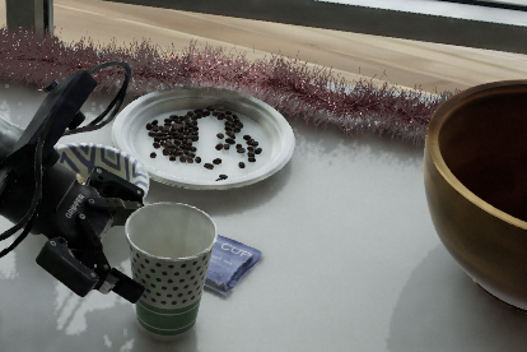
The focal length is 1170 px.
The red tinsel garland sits 150 cm from the camera.
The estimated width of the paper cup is 7 cm.
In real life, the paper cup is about 13 cm long.
